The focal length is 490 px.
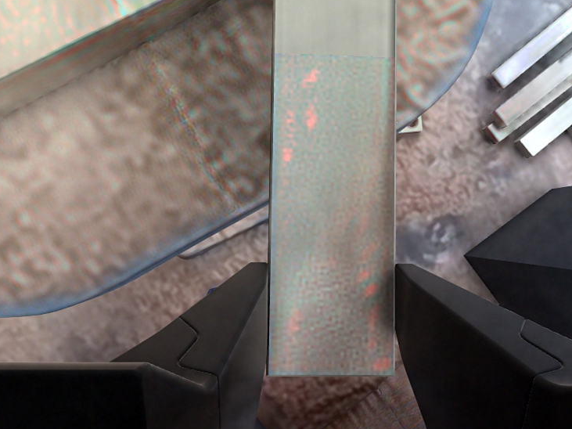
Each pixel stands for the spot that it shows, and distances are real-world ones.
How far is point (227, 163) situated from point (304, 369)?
0.076 m

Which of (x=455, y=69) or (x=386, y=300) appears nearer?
(x=386, y=300)

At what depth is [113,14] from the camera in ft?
0.441

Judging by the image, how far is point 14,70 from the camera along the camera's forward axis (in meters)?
0.133

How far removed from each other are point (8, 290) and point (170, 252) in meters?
0.053

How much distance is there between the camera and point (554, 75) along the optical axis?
1.889 feet

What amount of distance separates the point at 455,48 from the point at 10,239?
158mm

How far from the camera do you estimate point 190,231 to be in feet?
0.524

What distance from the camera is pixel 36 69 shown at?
0.138 m

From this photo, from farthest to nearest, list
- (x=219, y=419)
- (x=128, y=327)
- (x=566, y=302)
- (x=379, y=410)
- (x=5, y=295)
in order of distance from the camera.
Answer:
(x=128, y=327) > (x=379, y=410) > (x=566, y=302) > (x=5, y=295) > (x=219, y=419)

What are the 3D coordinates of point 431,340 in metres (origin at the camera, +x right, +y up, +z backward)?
(0.025, -0.022, -0.085)

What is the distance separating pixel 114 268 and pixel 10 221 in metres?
0.035

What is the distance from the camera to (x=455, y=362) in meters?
0.077

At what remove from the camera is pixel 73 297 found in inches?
6.27

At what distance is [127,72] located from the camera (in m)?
0.153

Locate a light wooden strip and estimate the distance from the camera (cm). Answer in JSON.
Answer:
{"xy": [324, 198], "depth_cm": 10.5}

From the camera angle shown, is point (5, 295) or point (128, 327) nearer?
point (5, 295)

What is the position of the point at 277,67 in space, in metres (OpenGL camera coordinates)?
(-0.002, 0.032, -0.106)
